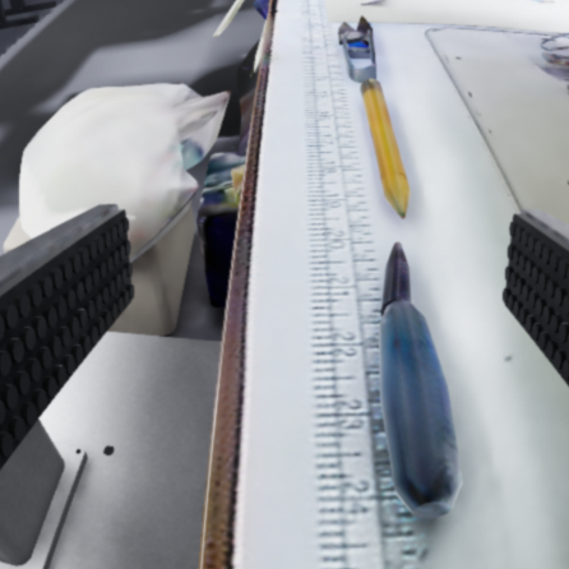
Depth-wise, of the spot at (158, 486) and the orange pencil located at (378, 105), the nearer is the orange pencil located at (378, 105).
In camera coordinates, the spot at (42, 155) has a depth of 1152 mm.
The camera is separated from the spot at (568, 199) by 232 mm.
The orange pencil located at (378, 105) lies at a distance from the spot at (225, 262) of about 918 mm.
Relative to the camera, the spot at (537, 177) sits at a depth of 245 mm.
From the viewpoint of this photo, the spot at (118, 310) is 116 mm away.
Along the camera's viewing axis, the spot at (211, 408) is 690 mm out.
